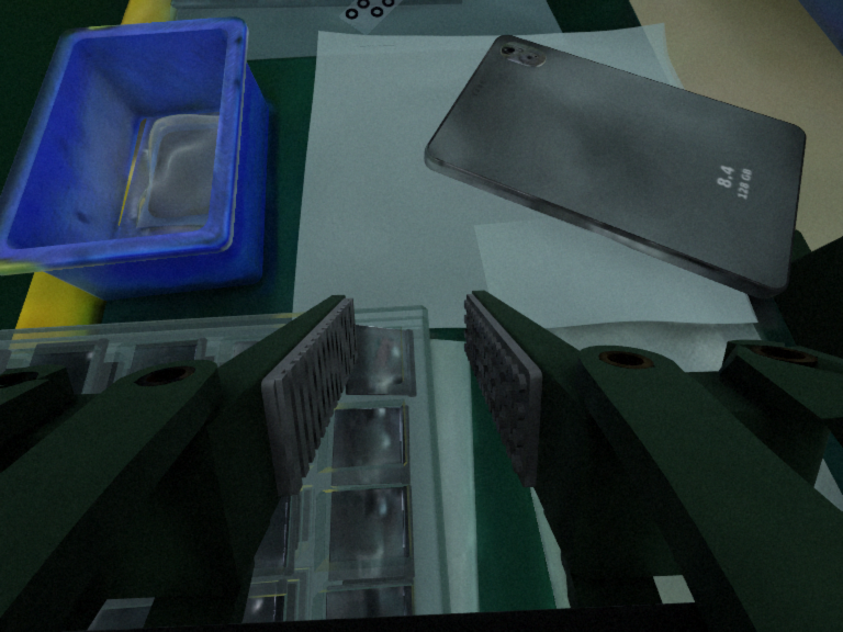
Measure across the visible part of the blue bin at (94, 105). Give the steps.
True size ≈ 15.0 cm
Edge pixels: (134, 24), (134, 297)
Apparent size = 297 - 24 = 273 px
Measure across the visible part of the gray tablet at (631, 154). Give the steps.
True size ≈ 20.4 cm
Edge pixels: (463, 89), (796, 219)
Apparent size = √((796 - 463)² + (219 - 89)²) = 357 px
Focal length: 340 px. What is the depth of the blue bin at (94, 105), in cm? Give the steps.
Distance from the camera = focal length × true size / apparent size = 340 × 15.0 / 273 = 18.7 cm
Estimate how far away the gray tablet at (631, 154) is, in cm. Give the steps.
Distance from the camera = focal length × true size / apparent size = 340 × 20.4 / 357 = 19.4 cm
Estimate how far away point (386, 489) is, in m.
0.120
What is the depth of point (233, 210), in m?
0.151
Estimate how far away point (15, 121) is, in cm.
24.0
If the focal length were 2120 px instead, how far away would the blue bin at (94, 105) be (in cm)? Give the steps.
Distance from the camera = focal length × true size / apparent size = 2120 × 15.0 / 273 = 116.5 cm
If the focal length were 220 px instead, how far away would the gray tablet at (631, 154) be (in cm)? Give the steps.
Distance from the camera = focal length × true size / apparent size = 220 × 20.4 / 357 = 12.6 cm
